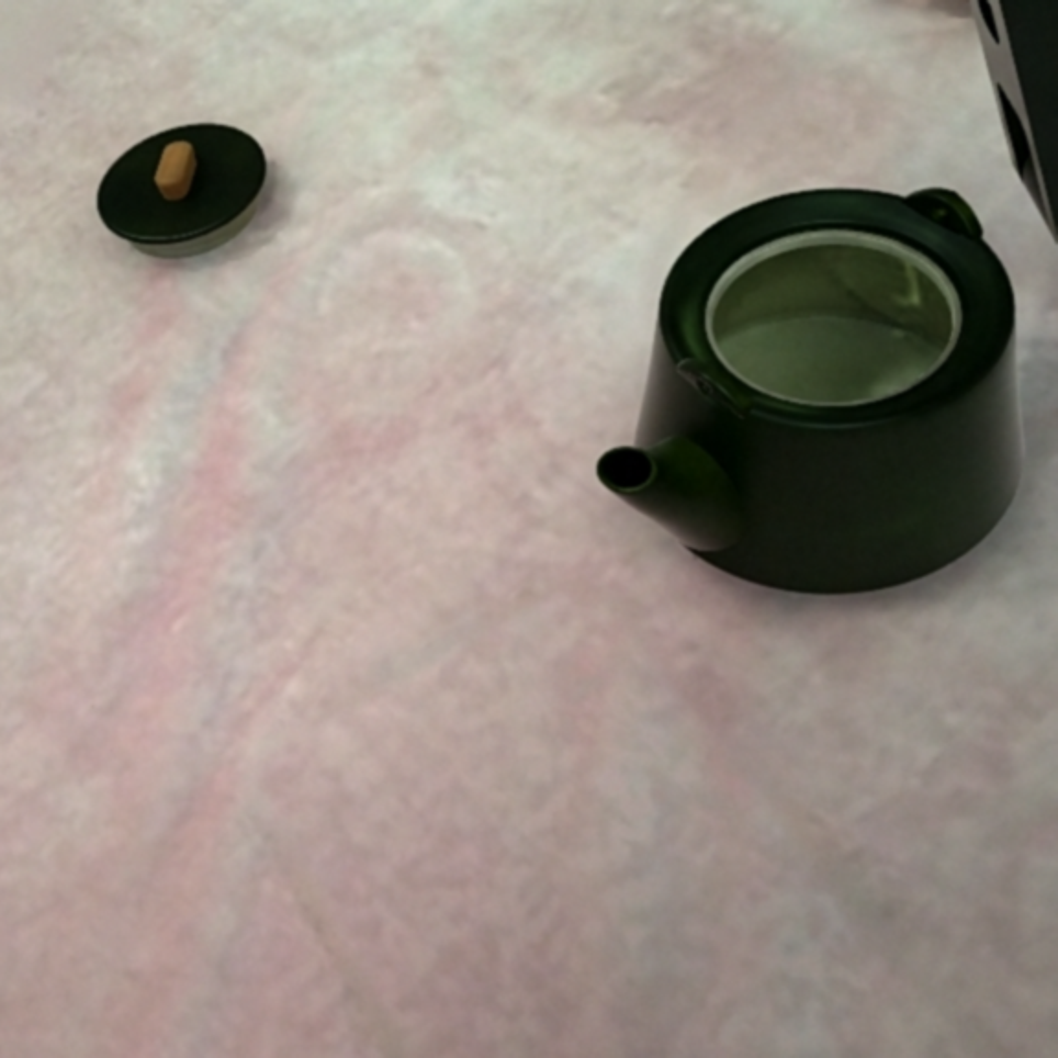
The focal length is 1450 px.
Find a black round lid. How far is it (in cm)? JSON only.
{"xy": [164, 171], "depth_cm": 47.8}
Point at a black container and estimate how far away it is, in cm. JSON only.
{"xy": [812, 439], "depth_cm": 32.1}
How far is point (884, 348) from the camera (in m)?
0.39
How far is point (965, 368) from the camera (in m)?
0.32
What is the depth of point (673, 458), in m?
0.34
